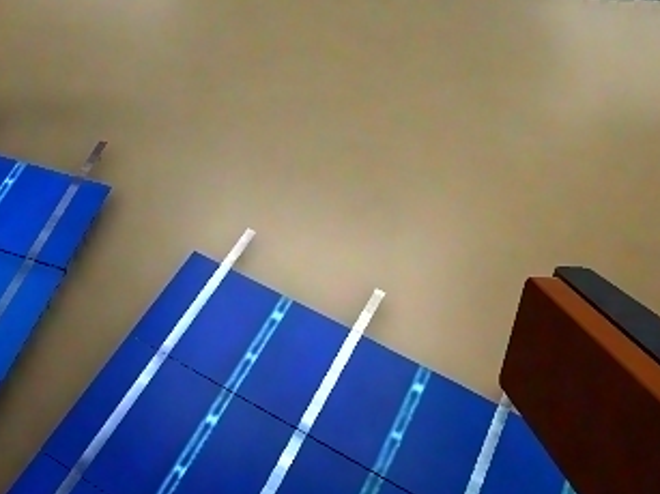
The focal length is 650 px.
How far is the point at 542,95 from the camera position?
23.5 cm

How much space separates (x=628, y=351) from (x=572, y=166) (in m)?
0.163

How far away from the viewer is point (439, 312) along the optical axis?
0.569 feet

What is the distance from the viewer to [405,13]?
25.1 cm

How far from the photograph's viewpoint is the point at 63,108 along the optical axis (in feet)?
0.628

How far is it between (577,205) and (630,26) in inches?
3.78

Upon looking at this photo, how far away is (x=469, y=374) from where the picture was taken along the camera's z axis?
0.538 feet

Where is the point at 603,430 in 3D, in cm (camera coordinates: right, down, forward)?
(2.3, 1.6, 6.3)

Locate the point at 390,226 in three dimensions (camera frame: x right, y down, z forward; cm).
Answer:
(1.4, -0.5, 18.8)

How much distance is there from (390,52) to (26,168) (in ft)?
0.420

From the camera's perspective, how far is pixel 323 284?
0.561 ft

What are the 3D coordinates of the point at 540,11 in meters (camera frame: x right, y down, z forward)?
(0.070, -0.083, 0.265)

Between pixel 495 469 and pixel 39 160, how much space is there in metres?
0.142

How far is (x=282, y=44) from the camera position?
0.229m

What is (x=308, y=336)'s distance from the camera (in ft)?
0.520

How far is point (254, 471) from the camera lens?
0.135 m
